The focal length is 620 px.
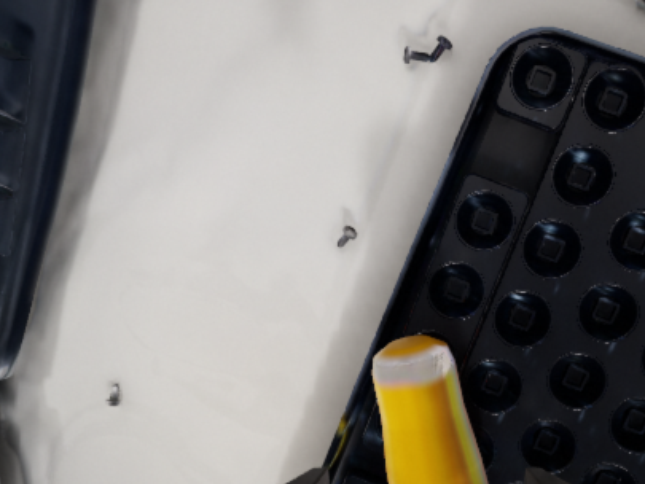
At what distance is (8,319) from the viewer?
201 millimetres

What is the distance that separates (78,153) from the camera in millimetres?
203

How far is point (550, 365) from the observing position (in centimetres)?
14.9

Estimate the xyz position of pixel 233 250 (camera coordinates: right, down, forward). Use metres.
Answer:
(-0.025, 0.003, 0.189)

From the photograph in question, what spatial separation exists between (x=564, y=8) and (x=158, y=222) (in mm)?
128

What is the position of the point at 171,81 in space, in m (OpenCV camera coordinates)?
(-0.041, -0.044, 0.192)

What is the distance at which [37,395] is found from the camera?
21.3 cm

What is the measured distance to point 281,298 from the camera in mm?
185

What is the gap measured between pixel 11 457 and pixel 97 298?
0.07 meters

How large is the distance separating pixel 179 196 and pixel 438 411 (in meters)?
0.10

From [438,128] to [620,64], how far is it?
48mm

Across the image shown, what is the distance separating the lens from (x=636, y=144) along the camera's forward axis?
141 mm

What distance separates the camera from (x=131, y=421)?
0.20 metres

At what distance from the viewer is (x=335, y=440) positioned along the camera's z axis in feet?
0.54

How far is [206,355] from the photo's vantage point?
194 mm

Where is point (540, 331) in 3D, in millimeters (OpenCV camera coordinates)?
(56, 23, 151)

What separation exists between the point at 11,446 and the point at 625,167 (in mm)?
208
